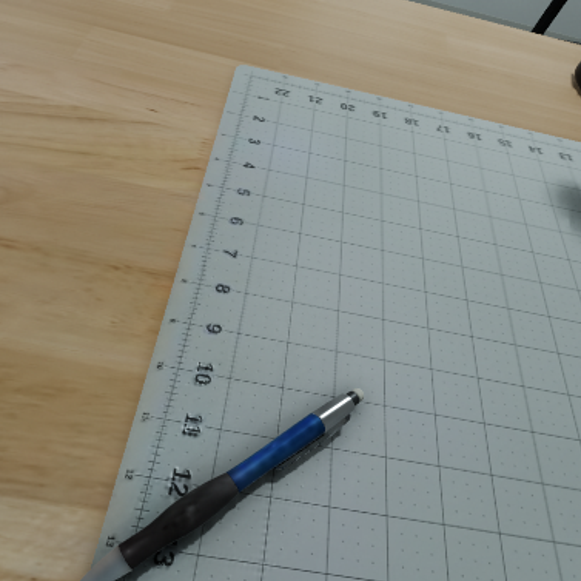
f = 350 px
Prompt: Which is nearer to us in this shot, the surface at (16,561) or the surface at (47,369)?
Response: surface at (16,561)

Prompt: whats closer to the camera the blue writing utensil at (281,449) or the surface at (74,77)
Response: blue writing utensil at (281,449)

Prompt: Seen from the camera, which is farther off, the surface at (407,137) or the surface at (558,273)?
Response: surface at (407,137)

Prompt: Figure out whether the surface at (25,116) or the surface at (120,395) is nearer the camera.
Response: surface at (120,395)

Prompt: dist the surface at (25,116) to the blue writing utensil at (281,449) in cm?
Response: 26.4

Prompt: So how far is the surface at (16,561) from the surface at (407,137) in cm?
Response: 34.8

